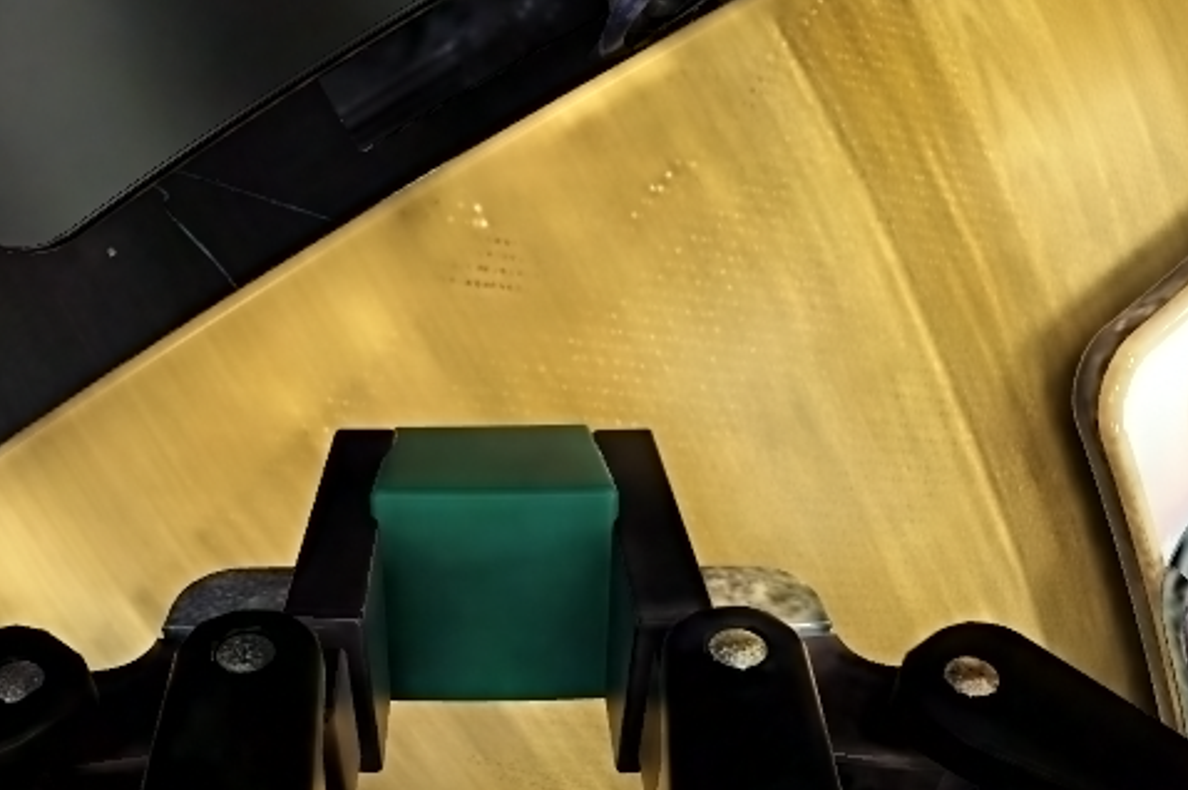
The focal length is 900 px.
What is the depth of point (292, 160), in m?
0.862
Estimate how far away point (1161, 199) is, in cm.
15.2
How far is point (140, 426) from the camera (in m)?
0.158
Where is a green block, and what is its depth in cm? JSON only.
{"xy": [510, 513], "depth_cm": 8.9}
